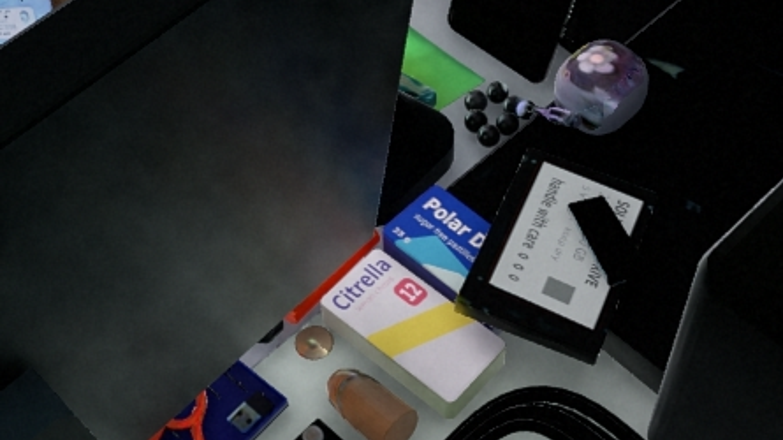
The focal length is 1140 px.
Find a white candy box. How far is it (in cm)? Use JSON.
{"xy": [419, 330], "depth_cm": 55.4}
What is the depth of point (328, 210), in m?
0.453
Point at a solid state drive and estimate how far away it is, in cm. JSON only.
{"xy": [553, 271], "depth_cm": 54.4}
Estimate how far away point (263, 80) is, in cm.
32.9
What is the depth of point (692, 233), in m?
0.579
